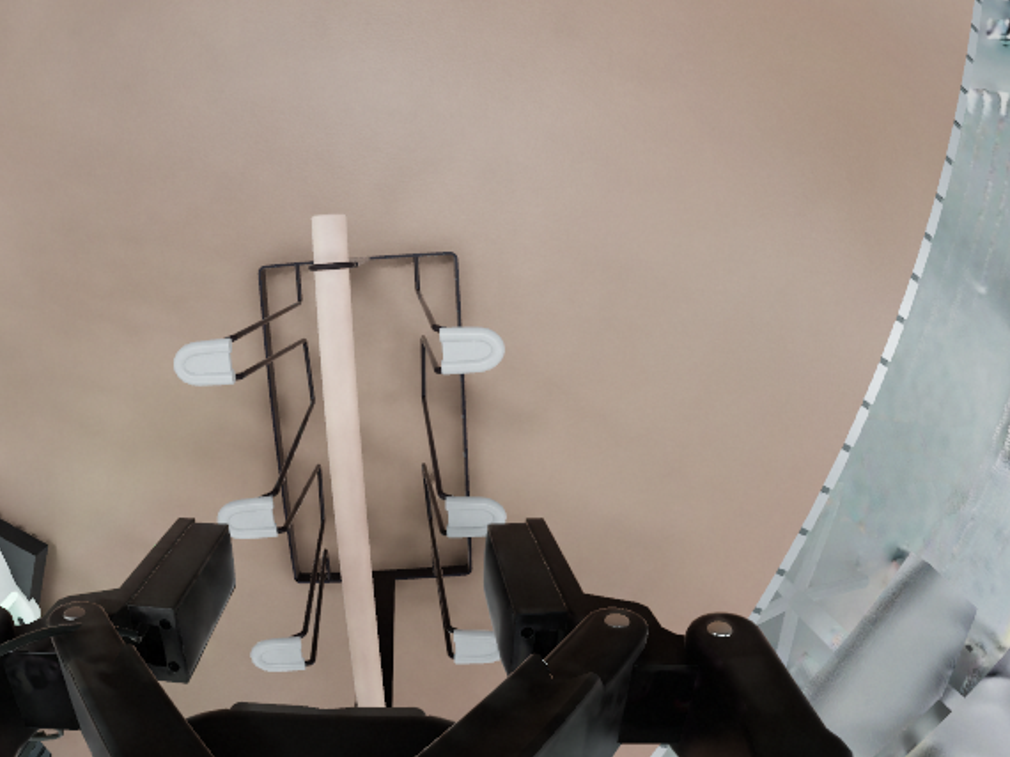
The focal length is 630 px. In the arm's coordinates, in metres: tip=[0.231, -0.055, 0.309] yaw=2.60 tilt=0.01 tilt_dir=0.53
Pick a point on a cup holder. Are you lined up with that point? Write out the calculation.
Cup holder: at (208, 360)
Spot straight below the gripper: (388, 374)
Error right in the image ≈ -0.071 m
Error up in the image ≈ 0.035 m
Image right, in the arm's axes = (cos(yaw), sin(yaw)) = (cos(2.60), sin(2.60)) = (-0.857, 0.516)
Image up, in the arm's axes = (-sin(yaw), cos(yaw)) = (-0.516, -0.857)
Move = error right × image right + error up × image up = -0.071 × (-0.857, 0.516) + 0.035 × (-0.516, -0.857) = (0.043, -0.067) m
Goal = tip + move = (0.231, -0.055) + (0.043, -0.067) = (0.274, -0.122) m
Length of the move = √(0.043² + (-0.067)²) = 0.080 m
Lined up (within 0.02 m)? 0.080 ≥ 0.02, so no
